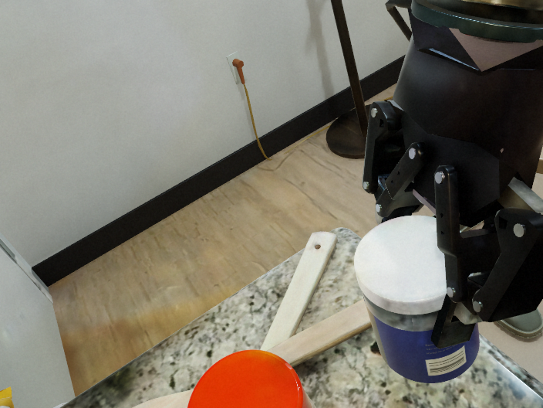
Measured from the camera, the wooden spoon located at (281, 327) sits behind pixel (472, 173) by 0.2 m.
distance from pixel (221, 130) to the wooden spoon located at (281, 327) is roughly 1.7 m
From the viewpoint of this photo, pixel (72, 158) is 1.8 m away.
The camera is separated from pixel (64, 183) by 1.8 m.
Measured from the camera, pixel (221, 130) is 2.1 m away.
